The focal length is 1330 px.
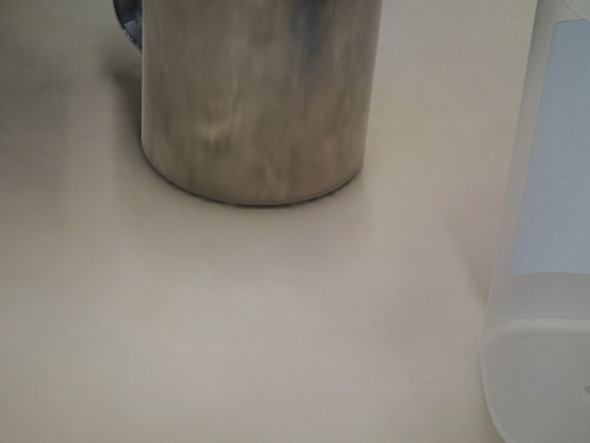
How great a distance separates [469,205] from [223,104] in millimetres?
93

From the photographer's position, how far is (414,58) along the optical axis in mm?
532

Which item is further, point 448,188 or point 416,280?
point 448,188

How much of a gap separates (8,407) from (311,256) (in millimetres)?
111

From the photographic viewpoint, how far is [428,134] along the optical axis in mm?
486

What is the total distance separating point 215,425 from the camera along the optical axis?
0.356 m

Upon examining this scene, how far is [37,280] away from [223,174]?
2.79 inches

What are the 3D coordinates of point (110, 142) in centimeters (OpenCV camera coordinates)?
(-6.5, -2.8, 46.6)

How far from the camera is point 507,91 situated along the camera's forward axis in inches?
20.28

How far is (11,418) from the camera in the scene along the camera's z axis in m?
0.353

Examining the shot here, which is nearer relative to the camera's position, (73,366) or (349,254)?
(73,366)

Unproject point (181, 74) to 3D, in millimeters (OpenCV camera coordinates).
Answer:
(-36, -46, 419)

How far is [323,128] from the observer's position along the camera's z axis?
0.428 m

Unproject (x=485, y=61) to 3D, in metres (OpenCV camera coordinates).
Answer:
(0.076, -0.064, 0.534)

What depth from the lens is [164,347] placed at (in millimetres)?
380

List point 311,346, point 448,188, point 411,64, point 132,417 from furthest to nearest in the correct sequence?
point 411,64
point 448,188
point 311,346
point 132,417

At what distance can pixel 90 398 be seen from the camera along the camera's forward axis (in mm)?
361

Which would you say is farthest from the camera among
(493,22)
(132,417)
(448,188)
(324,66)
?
(493,22)

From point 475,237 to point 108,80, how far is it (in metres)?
0.156

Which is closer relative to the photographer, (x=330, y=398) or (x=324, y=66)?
(x=330, y=398)

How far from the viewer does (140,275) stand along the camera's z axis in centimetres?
40.6

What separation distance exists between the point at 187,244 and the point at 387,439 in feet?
0.330

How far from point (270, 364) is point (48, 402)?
2.48 inches
